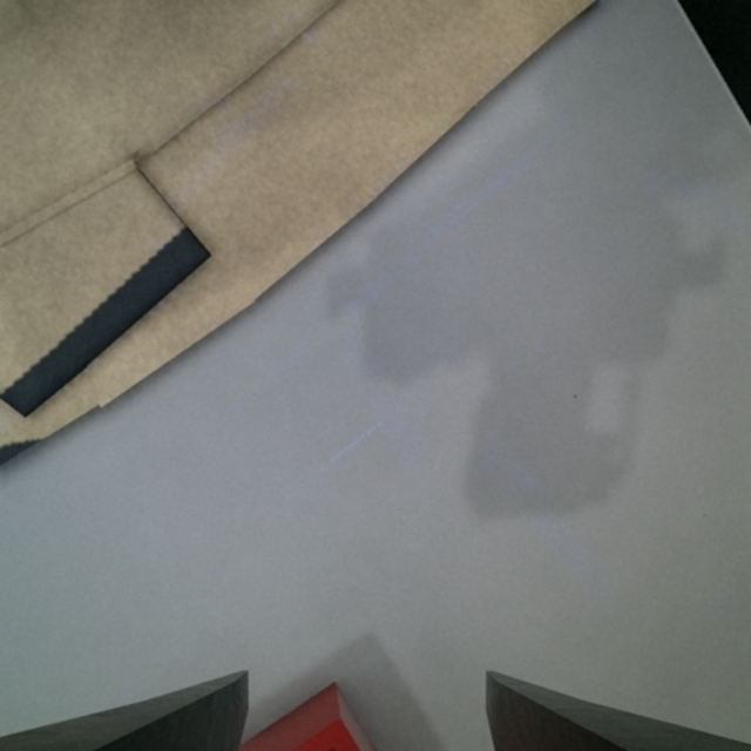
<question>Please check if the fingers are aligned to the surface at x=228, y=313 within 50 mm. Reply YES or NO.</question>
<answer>NO</answer>
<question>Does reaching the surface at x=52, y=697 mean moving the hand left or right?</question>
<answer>Confirmed: left.</answer>
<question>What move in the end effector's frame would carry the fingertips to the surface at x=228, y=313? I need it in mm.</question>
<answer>Measured from the fingertips in gripper coordinates, the surface at x=228, y=313 lies 65 mm left, 95 mm up and 145 mm forward.</answer>
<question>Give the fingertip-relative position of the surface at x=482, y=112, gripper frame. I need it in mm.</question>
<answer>About 56 mm right, 197 mm up and 182 mm forward.</answer>
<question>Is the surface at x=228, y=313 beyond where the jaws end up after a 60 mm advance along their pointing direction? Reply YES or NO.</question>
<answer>YES</answer>
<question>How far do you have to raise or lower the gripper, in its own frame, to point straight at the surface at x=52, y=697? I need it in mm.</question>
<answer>The up/down move of the end effector in its own frame that lines it up with the surface at x=52, y=697 is 72 mm down.</answer>
